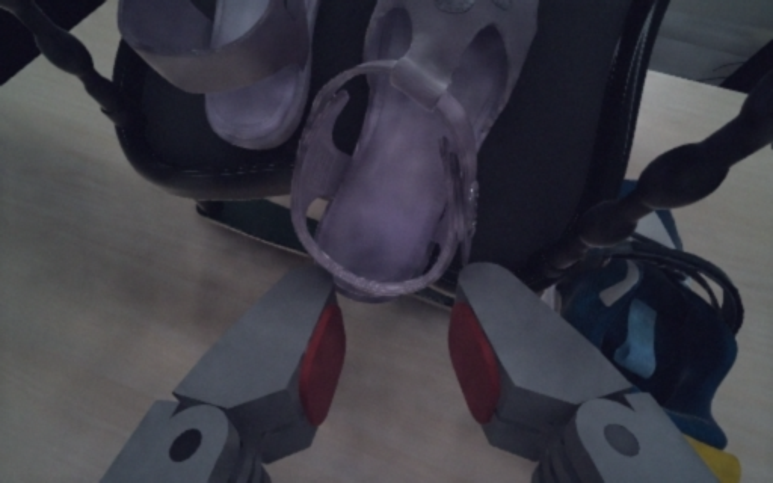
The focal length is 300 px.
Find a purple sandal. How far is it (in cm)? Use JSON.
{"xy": [412, 123], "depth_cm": 13.6}
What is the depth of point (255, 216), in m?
0.27
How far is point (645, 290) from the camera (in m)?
0.18
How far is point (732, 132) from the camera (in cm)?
6.8
